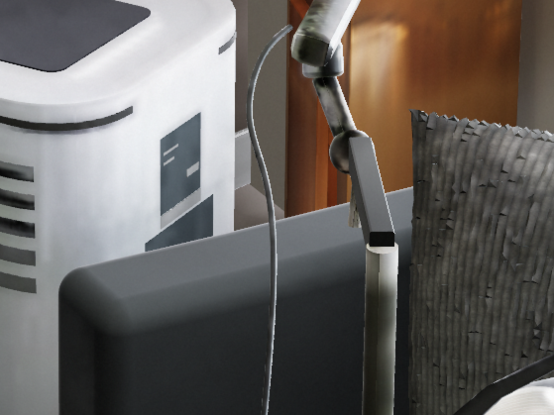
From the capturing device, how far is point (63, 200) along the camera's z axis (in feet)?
11.613

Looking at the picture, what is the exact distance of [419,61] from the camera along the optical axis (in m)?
4.048

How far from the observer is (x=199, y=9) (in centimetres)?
373.2

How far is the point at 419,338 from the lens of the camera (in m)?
3.350

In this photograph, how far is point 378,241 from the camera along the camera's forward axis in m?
2.479

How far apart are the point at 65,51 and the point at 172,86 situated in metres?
0.123

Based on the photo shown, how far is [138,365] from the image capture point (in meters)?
3.318

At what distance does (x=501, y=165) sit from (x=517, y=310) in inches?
6.41

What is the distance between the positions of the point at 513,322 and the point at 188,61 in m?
0.560

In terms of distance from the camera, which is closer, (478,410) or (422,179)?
(478,410)

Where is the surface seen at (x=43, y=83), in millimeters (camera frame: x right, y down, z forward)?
(-249, -132, 3544)

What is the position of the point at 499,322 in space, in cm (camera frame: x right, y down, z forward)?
(22.0, 11.3, 327.4)

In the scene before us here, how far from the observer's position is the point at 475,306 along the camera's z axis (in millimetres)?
3296

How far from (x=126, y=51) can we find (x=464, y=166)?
456 millimetres

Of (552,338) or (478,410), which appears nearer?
(478,410)

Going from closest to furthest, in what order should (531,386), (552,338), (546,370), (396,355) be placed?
(546,370) → (531,386) → (552,338) → (396,355)

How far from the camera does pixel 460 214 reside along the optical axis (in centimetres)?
334.2

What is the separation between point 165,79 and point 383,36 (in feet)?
1.541

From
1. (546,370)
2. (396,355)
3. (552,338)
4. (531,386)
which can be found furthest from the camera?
(396,355)

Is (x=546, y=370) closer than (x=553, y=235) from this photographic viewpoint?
Yes

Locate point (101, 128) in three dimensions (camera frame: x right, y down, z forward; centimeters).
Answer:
(-18.5, -8.4, 351.8)

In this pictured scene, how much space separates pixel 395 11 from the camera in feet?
13.073

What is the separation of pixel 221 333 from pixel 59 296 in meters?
0.168
